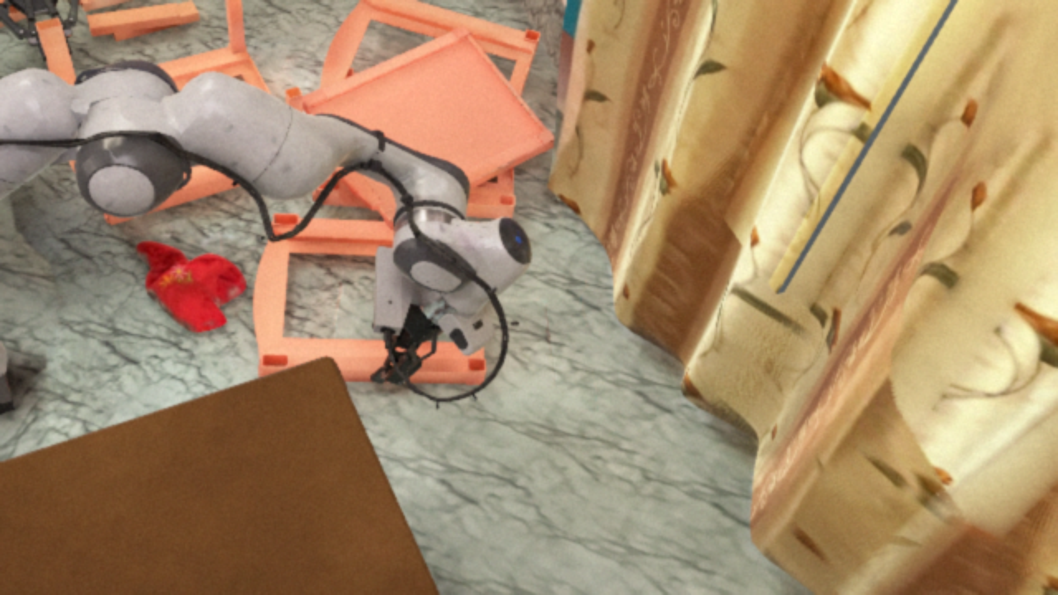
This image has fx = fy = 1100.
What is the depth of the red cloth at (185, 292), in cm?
177.3
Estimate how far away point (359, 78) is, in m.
1.899
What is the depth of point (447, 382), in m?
1.690
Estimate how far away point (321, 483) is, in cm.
115.1
